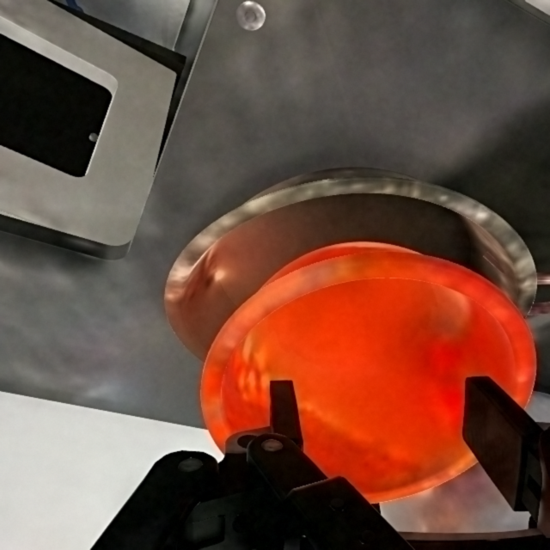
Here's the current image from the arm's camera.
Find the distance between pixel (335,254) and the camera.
around 164mm
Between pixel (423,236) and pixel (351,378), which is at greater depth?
pixel (351,378)
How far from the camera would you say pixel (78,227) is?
around 218mm
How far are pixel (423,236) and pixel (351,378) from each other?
around 72mm
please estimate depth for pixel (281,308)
around 210mm
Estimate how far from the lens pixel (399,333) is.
around 219mm
